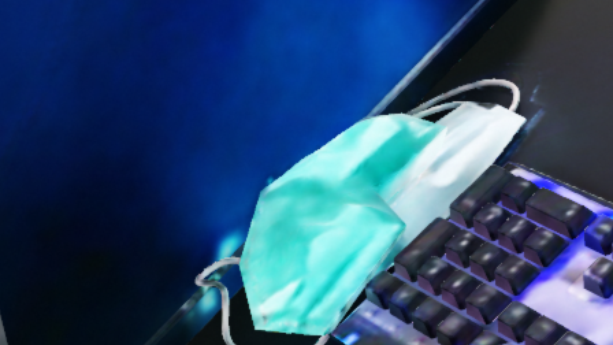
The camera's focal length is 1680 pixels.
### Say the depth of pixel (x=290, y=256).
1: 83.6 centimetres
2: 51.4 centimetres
1: 83.6 centimetres

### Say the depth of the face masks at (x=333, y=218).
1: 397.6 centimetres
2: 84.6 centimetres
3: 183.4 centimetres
2: 84.6 centimetres

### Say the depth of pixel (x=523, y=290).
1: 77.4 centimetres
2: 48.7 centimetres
1: 77.4 centimetres

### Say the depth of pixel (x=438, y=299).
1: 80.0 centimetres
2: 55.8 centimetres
1: 80.0 centimetres

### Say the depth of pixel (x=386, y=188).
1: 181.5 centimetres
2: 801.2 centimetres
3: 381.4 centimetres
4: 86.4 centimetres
4: 86.4 centimetres

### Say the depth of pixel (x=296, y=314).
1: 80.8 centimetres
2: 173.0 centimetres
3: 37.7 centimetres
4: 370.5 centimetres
1: 80.8 centimetres

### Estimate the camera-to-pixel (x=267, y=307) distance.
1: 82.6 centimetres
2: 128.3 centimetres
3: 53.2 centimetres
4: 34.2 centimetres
1: 82.6 centimetres

